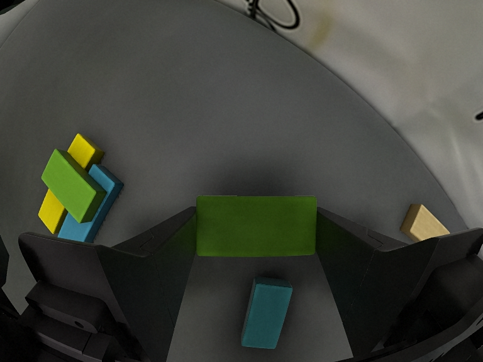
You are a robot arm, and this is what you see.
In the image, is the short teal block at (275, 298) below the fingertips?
yes
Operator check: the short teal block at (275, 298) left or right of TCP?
right
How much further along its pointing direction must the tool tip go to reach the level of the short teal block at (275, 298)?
0.5 cm
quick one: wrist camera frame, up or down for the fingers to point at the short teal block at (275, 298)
down
